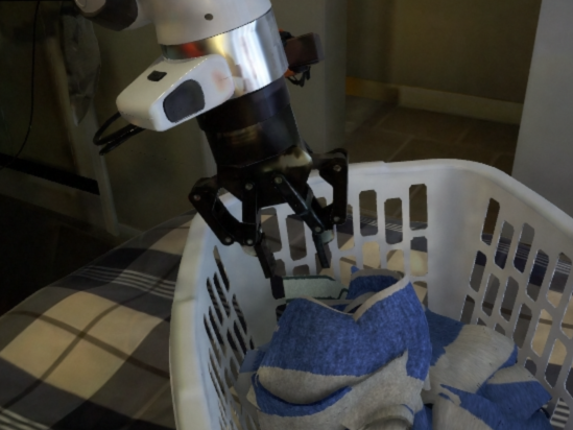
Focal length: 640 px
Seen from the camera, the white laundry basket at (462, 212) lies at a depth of 0.82 m.
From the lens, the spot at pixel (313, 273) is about 0.85 m away.
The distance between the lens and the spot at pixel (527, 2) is 2.08 m.
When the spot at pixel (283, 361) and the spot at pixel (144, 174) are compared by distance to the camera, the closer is the spot at pixel (283, 361).
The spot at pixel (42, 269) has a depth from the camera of 2.21 m.
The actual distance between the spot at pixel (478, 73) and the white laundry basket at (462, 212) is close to 1.60 m.
